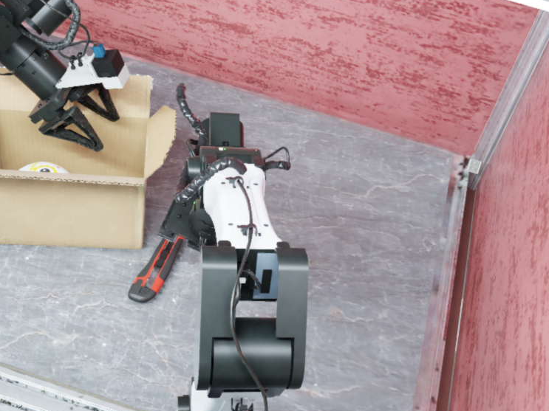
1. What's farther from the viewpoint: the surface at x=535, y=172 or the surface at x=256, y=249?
The surface at x=535, y=172
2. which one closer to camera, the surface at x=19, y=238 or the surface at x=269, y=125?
The surface at x=19, y=238
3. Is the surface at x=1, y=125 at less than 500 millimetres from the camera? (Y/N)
N
